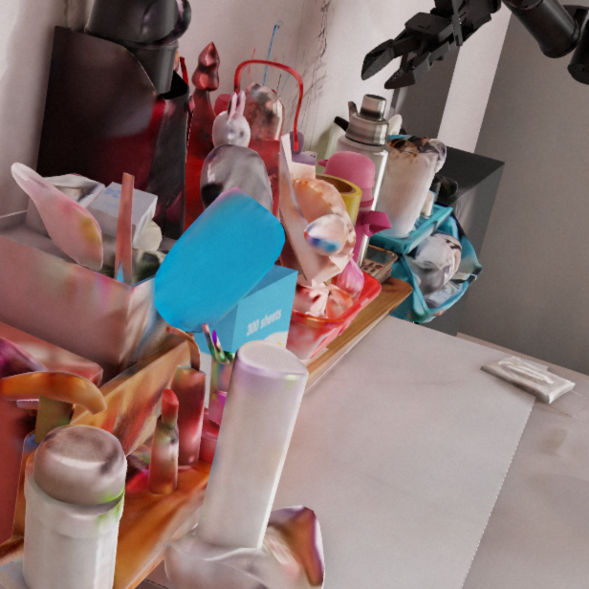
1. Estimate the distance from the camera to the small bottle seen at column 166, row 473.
0.982m
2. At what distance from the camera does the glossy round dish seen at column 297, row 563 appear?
0.967m
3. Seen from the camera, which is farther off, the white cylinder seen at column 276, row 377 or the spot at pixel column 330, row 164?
The spot at pixel column 330, row 164
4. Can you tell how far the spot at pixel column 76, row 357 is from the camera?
0.981m
